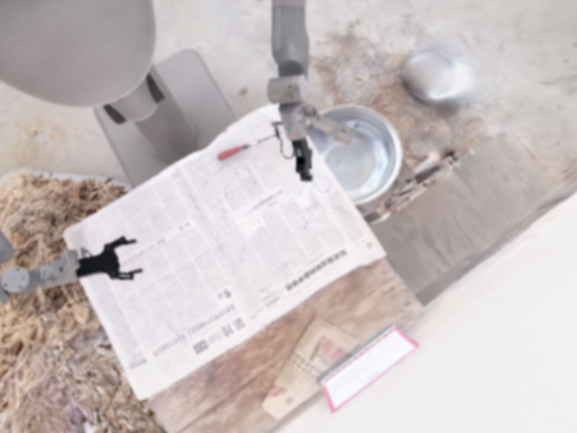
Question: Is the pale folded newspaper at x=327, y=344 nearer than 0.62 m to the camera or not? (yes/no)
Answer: no

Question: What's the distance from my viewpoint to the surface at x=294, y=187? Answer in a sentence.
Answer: By my estimate, the surface at x=294, y=187 is 1.24 m from the camera.

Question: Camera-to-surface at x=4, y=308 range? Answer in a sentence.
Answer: Measured from the camera, the surface at x=4, y=308 is 1.75 m away.

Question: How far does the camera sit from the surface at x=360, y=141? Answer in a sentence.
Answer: Measured from the camera, the surface at x=360, y=141 is 1.56 m away.

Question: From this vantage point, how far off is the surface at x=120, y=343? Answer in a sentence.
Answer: Along the camera's viewing axis, the surface at x=120, y=343 is 1.18 m out.

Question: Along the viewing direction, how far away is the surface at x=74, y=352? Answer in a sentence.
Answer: By my estimate, the surface at x=74, y=352 is 1.65 m from the camera.

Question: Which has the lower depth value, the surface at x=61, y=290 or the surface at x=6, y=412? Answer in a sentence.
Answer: Of the two, the surface at x=61, y=290 and the surface at x=6, y=412, the one nearest the camera is the surface at x=6, y=412.

